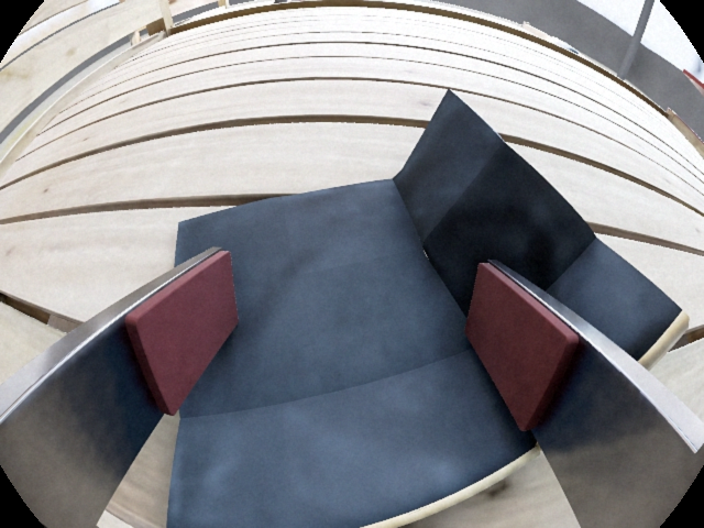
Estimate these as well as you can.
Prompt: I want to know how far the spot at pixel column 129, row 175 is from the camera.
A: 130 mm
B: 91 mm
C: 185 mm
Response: A: 130 mm

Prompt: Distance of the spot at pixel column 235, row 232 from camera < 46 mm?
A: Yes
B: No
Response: B: No

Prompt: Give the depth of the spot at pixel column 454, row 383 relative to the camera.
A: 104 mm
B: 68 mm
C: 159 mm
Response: B: 68 mm

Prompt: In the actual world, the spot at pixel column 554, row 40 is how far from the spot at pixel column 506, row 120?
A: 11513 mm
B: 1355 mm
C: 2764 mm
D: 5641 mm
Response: B: 1355 mm

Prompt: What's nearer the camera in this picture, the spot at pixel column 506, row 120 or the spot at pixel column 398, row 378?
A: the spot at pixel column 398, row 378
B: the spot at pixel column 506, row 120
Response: A: the spot at pixel column 398, row 378

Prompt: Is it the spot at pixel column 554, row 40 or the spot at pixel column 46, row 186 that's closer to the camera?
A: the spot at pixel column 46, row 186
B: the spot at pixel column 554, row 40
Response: A: the spot at pixel column 46, row 186

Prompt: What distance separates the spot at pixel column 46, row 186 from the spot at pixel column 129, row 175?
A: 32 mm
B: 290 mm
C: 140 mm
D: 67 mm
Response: C: 140 mm

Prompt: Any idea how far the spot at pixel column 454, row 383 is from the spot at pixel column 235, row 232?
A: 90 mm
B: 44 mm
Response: A: 90 mm

